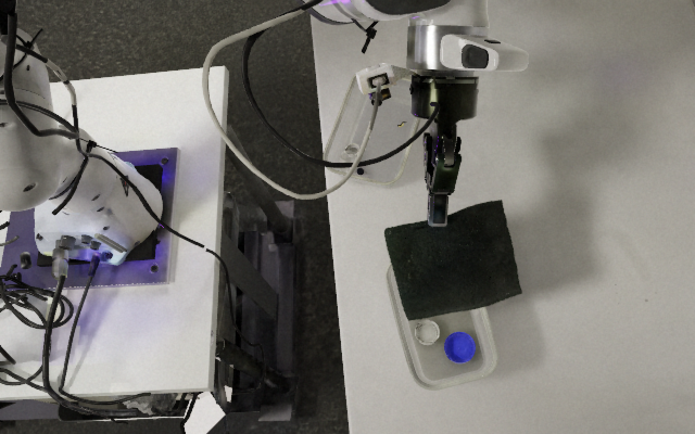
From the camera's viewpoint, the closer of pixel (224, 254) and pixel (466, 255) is pixel (466, 255).
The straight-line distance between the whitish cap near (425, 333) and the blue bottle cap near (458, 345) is 4.6 cm.
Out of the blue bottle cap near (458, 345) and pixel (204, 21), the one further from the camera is pixel (204, 21).
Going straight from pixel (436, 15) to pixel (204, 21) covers 171.1 cm.
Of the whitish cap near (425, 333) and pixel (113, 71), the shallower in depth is the whitish cap near (425, 333).
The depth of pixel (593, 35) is 99.4 cm.
